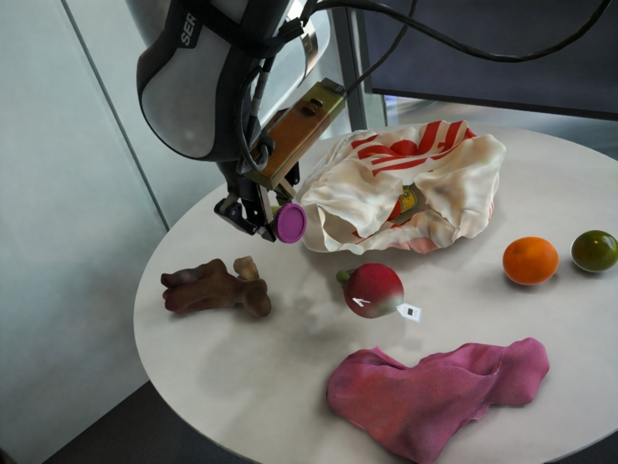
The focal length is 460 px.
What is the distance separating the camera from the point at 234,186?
53.8cm

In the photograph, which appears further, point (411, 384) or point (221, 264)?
point (221, 264)

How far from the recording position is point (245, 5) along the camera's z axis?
248 millimetres

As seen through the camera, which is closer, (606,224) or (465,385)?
(465,385)

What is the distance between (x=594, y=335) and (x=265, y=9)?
0.601 m

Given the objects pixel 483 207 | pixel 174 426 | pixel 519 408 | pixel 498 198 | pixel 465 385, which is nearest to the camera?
pixel 465 385

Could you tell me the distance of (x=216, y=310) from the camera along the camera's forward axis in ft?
2.647

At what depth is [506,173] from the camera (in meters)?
0.985

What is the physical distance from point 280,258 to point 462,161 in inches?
14.80

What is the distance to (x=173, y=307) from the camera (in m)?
0.782

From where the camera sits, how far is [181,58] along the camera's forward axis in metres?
0.291

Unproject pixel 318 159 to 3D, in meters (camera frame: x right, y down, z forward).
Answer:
(0.025, -0.190, 1.222)

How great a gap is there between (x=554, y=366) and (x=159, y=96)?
22.09 inches

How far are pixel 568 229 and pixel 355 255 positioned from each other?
0.368 metres

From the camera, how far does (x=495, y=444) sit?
52.3 cm

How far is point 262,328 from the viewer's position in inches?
29.49

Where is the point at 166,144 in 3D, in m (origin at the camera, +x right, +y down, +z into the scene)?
(-0.109, -0.068, 0.357)
